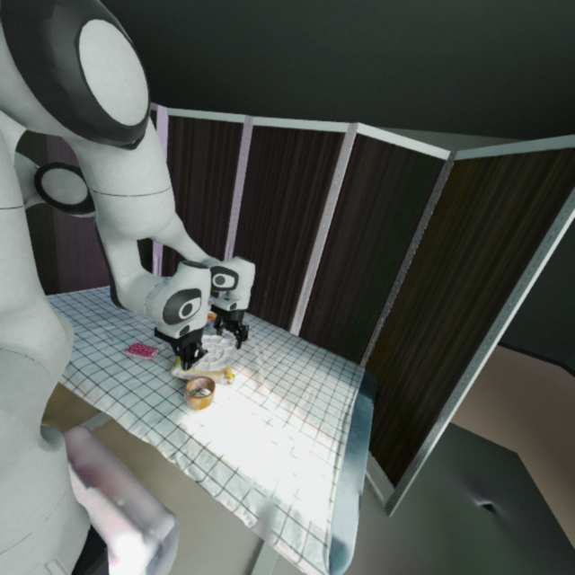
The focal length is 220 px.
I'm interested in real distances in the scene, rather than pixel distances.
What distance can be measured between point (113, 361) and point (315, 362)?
756 mm

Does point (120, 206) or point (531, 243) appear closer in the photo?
point (120, 206)

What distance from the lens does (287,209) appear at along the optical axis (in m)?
1.162

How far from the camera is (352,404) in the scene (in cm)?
79.9

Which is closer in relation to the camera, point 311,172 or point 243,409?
point 243,409

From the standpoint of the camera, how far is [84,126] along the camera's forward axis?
0.192 metres

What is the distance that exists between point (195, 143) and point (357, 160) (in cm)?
95.9

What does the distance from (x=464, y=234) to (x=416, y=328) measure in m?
0.465

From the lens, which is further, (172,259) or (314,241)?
(172,259)

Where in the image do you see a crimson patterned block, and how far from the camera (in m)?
[145, 350], 0.794 m

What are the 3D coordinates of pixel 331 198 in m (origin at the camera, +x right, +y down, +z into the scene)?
(0.211, -0.424, 1.043)

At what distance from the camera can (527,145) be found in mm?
764

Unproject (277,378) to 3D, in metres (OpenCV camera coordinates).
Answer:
(-0.039, 0.346, 0.836)

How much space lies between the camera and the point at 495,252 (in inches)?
32.65

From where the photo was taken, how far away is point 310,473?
0.555 meters

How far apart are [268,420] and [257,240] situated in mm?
925

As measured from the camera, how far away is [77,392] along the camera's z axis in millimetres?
640

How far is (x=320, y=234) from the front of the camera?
3.621ft
